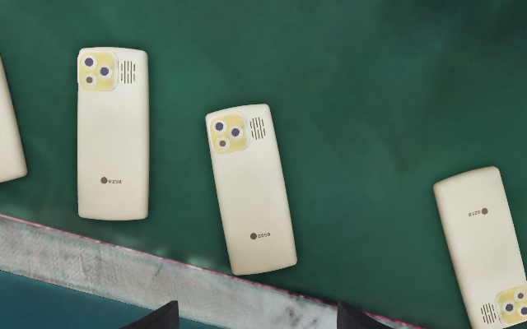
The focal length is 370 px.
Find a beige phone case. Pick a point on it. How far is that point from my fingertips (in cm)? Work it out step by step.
Where the fingertips would meet: pixel (257, 312), depth ≈ 17.3 cm
Beige phone case: pixel (253, 225), depth ≈ 29.4 cm
Ahead = object depth - fingertip depth = 29.4 - 17.3 = 12.1 cm
Right of the fingertips ≈ -0.6 cm
Down from the fingertips ≈ -2.1 cm
Distance = √(ahead² + right² + down²) = √(12.1² + (-0.6)² + (-2.1)²) = 12.3 cm
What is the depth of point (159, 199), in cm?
30.1
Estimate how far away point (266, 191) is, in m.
0.292
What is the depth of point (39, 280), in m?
0.299
